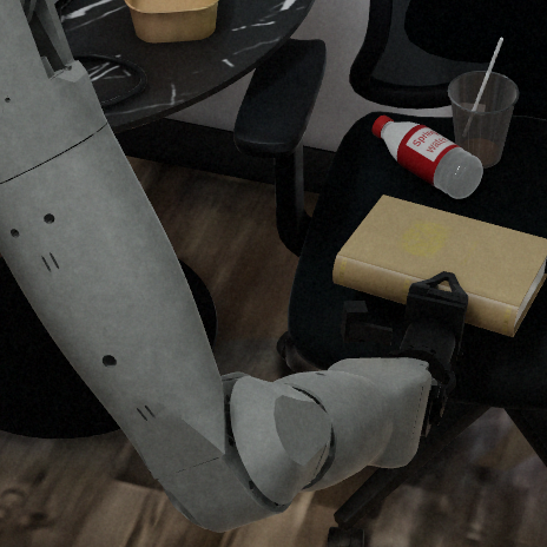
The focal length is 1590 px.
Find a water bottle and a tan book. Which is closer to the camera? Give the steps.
Water bottle: at (423, 155), depth ≈ 208.0 cm
Tan book: at (384, 244), depth ≈ 188.9 cm
Comparison: 188.9 < 208.0
Closer: tan book
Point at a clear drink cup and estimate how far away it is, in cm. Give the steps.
Position in the image: (476, 103)
Edges: (451, 109), (517, 99)
Size in the image = √((517 - 451)² + (109 - 99)²) = 67 px
Physical size ≈ 8.9 cm
Depth = focal length · physical size / size in the image = 1590 · 8.9 / 67 = 211.2 cm
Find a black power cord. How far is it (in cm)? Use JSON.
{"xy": [111, 58], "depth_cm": 184.4}
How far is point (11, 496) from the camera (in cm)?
227.8
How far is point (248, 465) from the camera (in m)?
1.218
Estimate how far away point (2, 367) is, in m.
2.442
